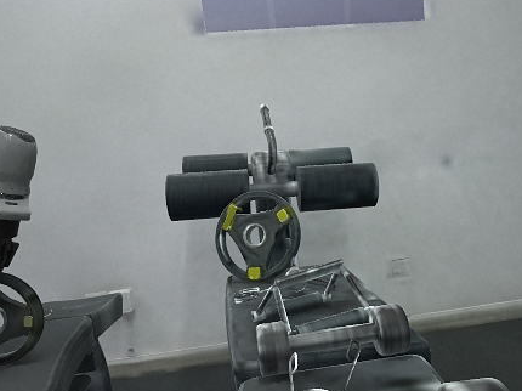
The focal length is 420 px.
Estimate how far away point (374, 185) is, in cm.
129.8
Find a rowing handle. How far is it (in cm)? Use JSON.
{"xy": [273, 307], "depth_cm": 86.3}
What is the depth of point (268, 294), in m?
0.805
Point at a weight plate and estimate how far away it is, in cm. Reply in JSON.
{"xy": [251, 258], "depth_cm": 118.0}
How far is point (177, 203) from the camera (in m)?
1.233
